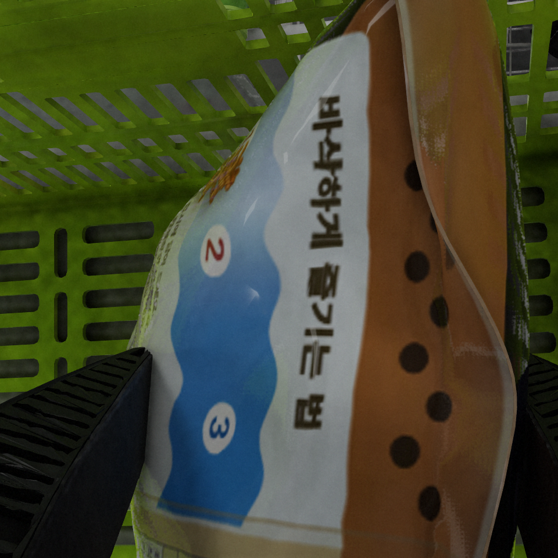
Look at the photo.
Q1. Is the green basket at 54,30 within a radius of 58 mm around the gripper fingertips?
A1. nope

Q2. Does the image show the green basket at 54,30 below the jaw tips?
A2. nope

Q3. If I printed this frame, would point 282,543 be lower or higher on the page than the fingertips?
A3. lower

